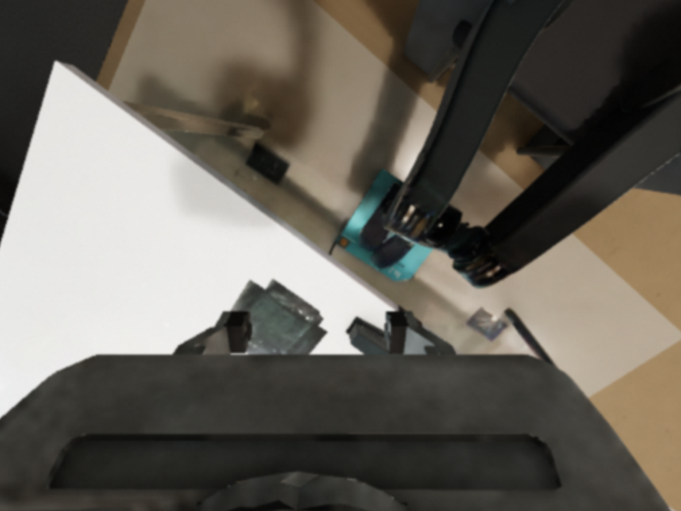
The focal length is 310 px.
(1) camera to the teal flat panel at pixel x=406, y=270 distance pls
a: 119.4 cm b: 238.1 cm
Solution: a
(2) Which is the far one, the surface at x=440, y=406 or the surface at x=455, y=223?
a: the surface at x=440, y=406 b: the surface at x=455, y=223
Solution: b
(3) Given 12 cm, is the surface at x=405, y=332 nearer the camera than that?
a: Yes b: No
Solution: b
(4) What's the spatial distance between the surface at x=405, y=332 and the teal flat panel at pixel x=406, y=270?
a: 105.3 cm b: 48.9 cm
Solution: a
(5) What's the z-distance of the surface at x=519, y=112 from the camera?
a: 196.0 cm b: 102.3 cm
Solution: b
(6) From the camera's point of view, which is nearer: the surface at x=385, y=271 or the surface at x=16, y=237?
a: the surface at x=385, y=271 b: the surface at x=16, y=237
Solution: b
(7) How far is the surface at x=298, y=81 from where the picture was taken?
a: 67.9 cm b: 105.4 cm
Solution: b
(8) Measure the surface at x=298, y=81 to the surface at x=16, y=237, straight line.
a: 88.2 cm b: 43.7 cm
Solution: a
